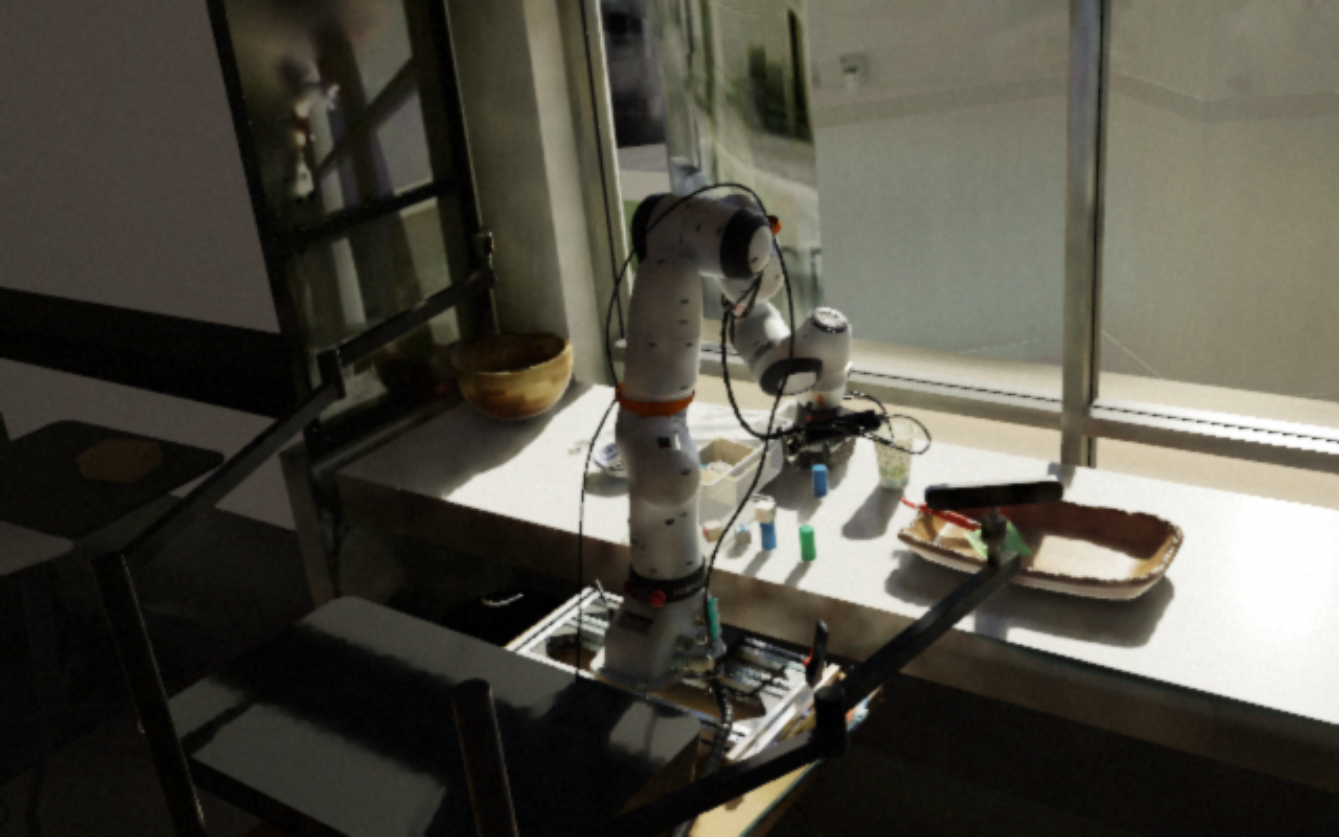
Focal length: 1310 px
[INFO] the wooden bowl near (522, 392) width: 0.9 feet
